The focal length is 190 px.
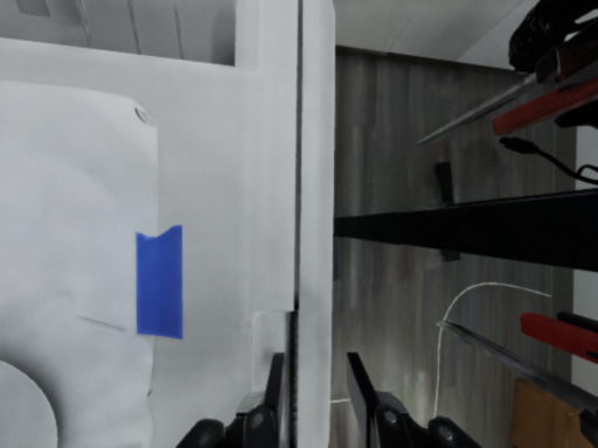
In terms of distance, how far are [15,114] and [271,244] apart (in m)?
0.15

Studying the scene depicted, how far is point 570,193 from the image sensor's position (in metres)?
0.68

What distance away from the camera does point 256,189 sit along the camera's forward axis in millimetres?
117

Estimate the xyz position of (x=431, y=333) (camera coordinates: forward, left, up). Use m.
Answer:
(1.244, -0.874, -0.720)

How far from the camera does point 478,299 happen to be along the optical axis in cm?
128.8

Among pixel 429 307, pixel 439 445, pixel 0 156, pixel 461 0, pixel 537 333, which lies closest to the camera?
pixel 439 445

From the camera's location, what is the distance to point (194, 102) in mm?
111

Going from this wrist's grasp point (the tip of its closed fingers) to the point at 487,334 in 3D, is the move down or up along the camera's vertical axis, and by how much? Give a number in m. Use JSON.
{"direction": "down", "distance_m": 0.668}

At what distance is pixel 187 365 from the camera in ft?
0.37

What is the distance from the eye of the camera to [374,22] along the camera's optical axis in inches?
37.31

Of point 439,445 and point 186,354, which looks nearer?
point 439,445

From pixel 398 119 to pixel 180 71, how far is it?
56.02 inches

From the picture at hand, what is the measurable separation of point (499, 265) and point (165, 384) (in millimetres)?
1904

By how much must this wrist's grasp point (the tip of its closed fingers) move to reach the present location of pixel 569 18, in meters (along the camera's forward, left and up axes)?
(0.065, -0.259, 0.299)

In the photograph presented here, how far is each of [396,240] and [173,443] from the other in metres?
0.44

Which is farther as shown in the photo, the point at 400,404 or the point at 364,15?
the point at 364,15

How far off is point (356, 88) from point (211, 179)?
1391 mm

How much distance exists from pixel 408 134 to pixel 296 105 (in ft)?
4.56

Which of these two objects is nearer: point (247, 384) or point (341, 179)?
point (247, 384)

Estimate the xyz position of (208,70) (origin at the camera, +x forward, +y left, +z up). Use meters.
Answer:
(0.113, 0.054, 0.092)

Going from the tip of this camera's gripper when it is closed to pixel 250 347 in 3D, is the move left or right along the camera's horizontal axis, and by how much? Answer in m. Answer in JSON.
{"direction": "left", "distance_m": 0.040}

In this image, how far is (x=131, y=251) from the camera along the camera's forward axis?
107mm

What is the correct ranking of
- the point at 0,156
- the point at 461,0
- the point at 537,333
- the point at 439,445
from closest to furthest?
the point at 439,445 → the point at 0,156 → the point at 537,333 → the point at 461,0

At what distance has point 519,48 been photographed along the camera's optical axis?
0.19m

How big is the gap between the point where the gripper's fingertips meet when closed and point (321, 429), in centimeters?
5.8

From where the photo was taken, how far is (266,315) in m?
0.14

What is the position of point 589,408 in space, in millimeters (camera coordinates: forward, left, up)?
(115, -176, -112)
